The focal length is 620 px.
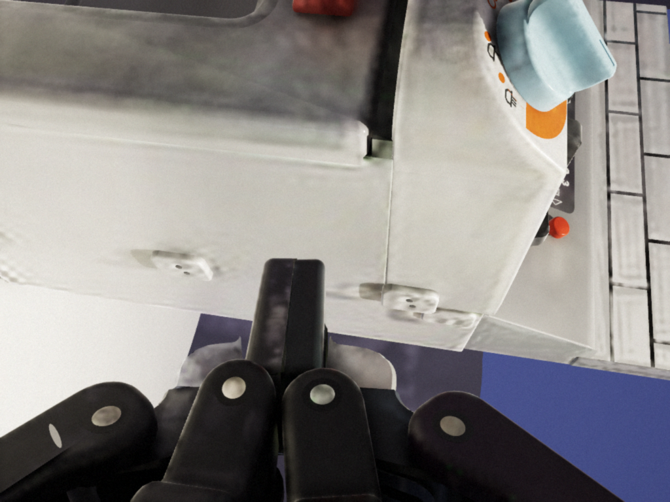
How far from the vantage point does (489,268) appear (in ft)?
1.017

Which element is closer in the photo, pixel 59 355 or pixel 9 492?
pixel 9 492

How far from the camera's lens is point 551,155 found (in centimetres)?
22.6

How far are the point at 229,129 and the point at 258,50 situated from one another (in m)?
0.036

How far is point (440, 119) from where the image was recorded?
219 millimetres

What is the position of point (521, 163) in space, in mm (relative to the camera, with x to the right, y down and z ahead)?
(69, -33, 230)

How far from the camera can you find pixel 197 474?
81mm

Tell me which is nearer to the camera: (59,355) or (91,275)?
(91,275)

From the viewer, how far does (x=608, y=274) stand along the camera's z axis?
45.7cm

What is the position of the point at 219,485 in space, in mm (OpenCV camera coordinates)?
(-15, 30, 79)

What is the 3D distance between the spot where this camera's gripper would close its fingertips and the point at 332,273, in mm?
208

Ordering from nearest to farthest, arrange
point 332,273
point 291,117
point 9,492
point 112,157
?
point 9,492 → point 291,117 → point 112,157 → point 332,273

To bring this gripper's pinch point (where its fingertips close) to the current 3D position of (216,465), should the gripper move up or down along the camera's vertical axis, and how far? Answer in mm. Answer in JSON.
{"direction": "down", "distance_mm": 20}

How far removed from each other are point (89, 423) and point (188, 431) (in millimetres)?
15

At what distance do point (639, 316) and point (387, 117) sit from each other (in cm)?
30.1

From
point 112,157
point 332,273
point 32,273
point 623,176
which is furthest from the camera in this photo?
point 623,176

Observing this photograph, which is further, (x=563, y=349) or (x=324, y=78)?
(x=563, y=349)

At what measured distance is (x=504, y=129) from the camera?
0.710ft

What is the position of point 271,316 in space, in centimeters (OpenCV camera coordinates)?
(-1.2, 1.2, 11.4)

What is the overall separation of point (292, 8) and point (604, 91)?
371 mm

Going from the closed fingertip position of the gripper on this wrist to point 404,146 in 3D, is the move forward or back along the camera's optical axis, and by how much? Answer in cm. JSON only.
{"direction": "forward", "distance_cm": 9.4}

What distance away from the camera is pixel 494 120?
0.706 feet

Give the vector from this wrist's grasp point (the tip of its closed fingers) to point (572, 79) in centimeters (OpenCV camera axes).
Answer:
(9.3, -7.1, 8.2)

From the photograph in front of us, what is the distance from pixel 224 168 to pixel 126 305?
500 millimetres

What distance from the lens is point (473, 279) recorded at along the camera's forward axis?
32.3cm

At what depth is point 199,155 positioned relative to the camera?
263 millimetres

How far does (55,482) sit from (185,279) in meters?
0.324
